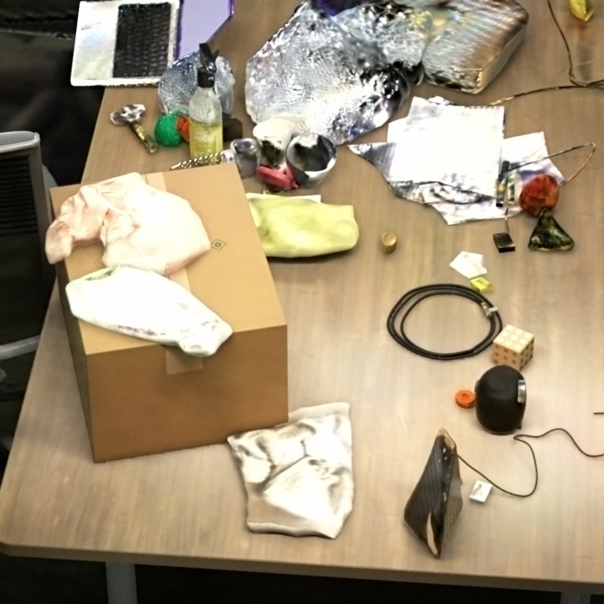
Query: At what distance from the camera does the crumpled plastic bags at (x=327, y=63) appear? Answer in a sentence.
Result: The depth is 15.6 ft.
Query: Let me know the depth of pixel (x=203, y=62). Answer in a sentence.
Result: I'd say 15.0 ft.
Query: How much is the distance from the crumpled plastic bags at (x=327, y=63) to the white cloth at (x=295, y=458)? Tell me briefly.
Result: Best guess: 3.5 ft.
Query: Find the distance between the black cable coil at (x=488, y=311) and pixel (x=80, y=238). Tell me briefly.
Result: Estimated: 2.6 ft.
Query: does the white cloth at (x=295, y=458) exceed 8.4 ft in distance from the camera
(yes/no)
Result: Yes
